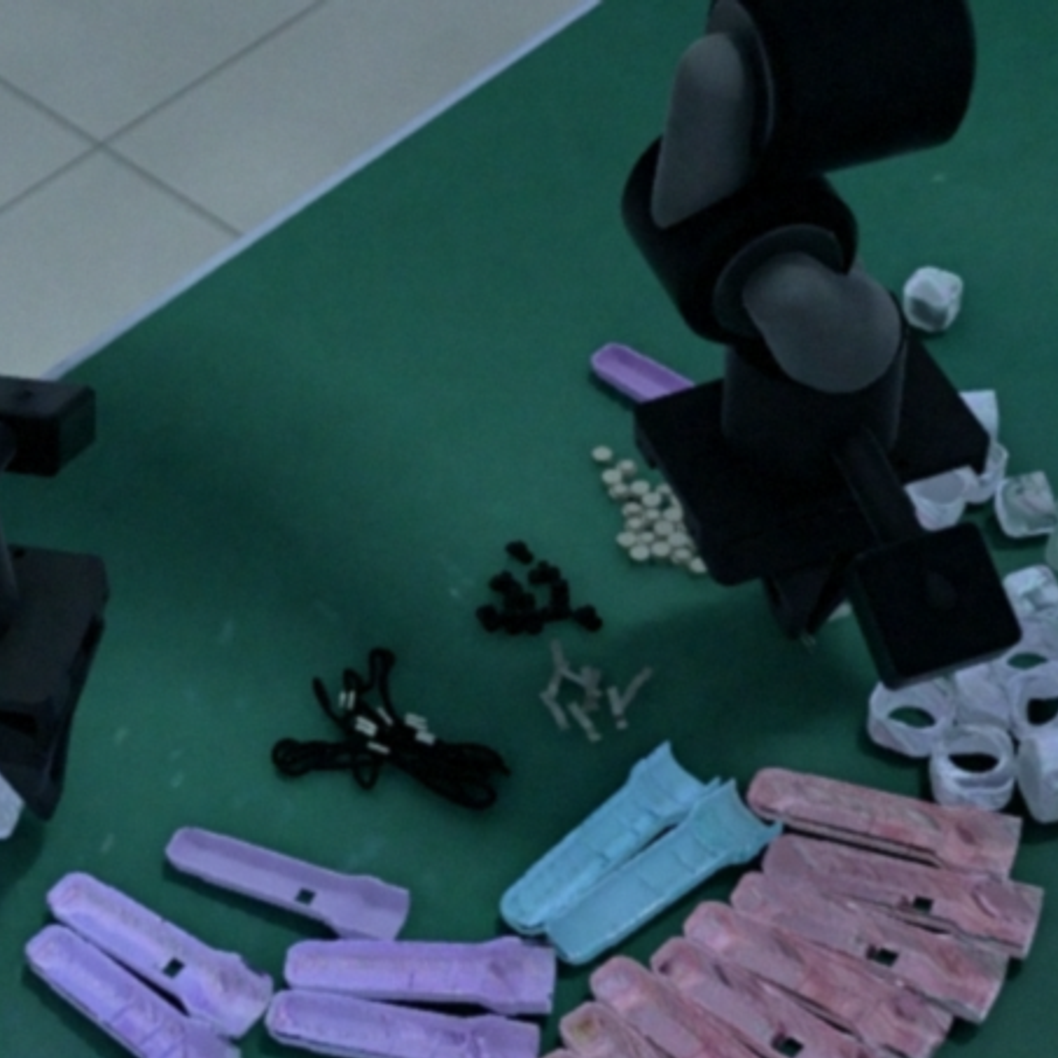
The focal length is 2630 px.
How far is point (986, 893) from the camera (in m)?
0.873
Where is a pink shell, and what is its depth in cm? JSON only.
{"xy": [888, 884], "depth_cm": 88.4}
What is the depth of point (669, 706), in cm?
94.9
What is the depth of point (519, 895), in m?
0.899
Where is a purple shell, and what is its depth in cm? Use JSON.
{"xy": [430, 1042], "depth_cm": 86.7}
